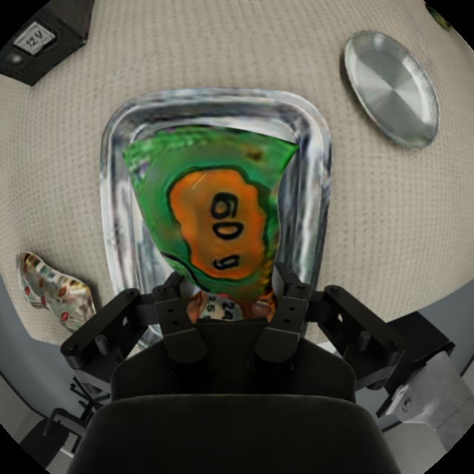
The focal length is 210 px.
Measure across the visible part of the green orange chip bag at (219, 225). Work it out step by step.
True size ≈ 8.2 cm
Opposite edges: (141, 215), (280, 234)
Size in pixels = √((280 − 141)² + (234 − 215)²) = 140 px
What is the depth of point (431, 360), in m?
0.239
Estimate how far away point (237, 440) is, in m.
0.017
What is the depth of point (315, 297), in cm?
10.5
